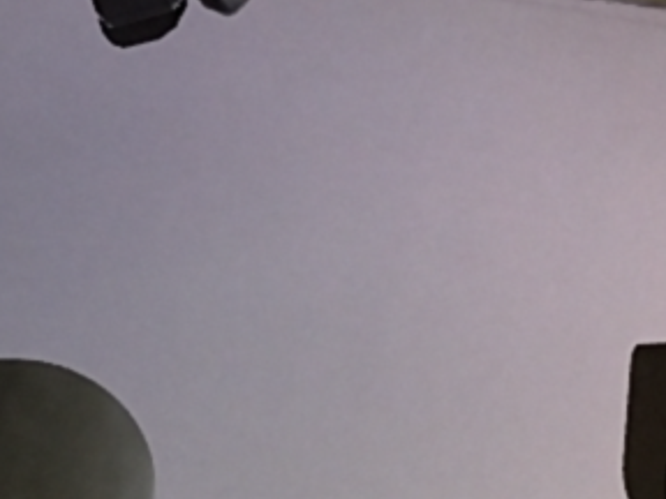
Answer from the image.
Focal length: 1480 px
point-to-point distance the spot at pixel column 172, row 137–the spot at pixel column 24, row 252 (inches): 4.5
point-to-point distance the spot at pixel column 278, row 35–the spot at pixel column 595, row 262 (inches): 9.0
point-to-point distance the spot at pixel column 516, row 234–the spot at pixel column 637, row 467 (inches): 26.2
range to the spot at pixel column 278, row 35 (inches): 34.5
